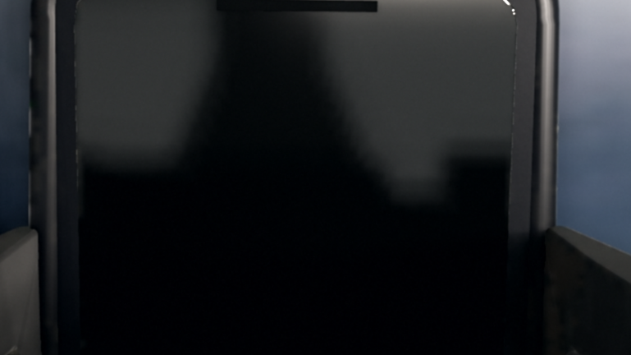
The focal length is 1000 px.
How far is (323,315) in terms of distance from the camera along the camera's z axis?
10.7 centimetres

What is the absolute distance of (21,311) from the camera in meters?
0.099

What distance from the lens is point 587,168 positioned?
0.143 m

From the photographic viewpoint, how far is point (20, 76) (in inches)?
5.47

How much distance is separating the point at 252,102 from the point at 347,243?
1.8 cm

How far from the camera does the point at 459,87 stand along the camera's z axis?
0.104 metres

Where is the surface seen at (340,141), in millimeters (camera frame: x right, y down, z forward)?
(3, -4, 104)

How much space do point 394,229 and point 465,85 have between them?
17 millimetres

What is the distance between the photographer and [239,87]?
0.103 meters

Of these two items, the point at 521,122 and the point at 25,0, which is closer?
the point at 521,122

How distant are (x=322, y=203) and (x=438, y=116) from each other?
0.050ft

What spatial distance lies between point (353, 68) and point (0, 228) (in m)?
0.065

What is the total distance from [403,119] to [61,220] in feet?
0.123

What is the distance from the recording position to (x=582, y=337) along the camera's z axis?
0.094m

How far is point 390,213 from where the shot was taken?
10.6 centimetres

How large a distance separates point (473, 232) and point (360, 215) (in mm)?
12

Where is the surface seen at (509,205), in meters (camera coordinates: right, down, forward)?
(0.020, 0.003, 0.106)

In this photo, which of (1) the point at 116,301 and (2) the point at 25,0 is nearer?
(1) the point at 116,301

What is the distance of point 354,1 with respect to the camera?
10.2 cm

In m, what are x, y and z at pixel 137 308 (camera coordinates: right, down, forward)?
(-0.019, 0.014, 0.106)

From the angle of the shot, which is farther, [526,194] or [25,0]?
[25,0]
